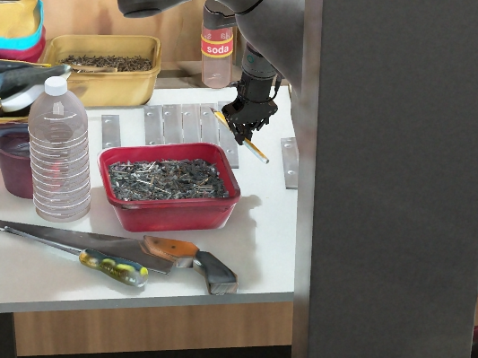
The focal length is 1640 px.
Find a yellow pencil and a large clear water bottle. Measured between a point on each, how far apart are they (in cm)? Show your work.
Yellow pencil: pixel (256, 152), depth ≈ 254.5 cm
Large clear water bottle: pixel (63, 146), depth ≈ 246.4 cm
Offset across the image ≈ 29.0 cm
Depth offset = 254.5 − 246.4 = 8.1 cm
Total distance = √(offset across the image² + depth offset²) = √(29.0² + 8.1²) = 30.1 cm
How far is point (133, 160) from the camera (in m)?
2.622
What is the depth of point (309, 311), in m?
2.135
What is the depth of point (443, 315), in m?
2.161
